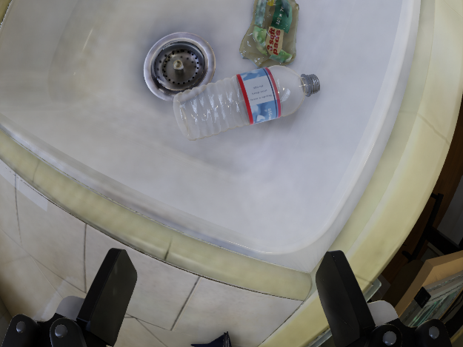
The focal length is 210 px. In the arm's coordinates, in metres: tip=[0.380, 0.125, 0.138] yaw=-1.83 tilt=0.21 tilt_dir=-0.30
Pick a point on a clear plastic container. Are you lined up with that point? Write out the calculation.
Clear plastic container: pixel (193, 121)
Where the gripper would land: (228, 152)
Gap right in the image ≈ -0.040 m
Gap up in the image ≈ 0.048 m
Image right, in the arm's axes = (cos(yaw), sin(yaw)) = (cos(-1.83), sin(-1.83)) = (-0.256, -0.967)
Image up, in the arm's axes = (-sin(yaw), cos(yaw)) = (0.967, -0.256)
Move = gap right × image right + gap up × image up = -0.040 × (-0.256, -0.967) + 0.048 × (0.967, -0.256) = (0.057, 0.026) m
Target = tip + move = (0.380, 0.125) + (0.057, 0.026) = (0.437, 0.151) m
Length of the move = √(0.057² + 0.026²) = 0.063 m
Lined up (within 0.02 m)? 0.063 ≥ 0.02, so no
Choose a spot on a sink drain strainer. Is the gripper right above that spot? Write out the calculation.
Sink drain strainer: pixel (178, 58)
Where the gripper would land: (228, 152)
Gap right in the image ≈ -0.079 m
Gap up in the image ≈ 0.149 m
Image right, in the arm's axes = (cos(yaw), sin(yaw)) = (cos(-1.83), sin(-1.83)) = (-0.256, -0.967)
Image up, in the arm's axes = (-sin(yaw), cos(yaw)) = (0.967, -0.256)
Move = gap right × image right + gap up × image up = -0.079 × (-0.256, -0.967) + 0.149 × (0.967, -0.256) = (0.164, 0.038) m
Target = tip + move = (0.380, 0.125) + (0.164, 0.038) = (0.544, 0.163) m
Length of the move = √(0.164² + 0.038²) = 0.168 m
Lined up (within 0.02 m)? 0.168 ≥ 0.02, so no
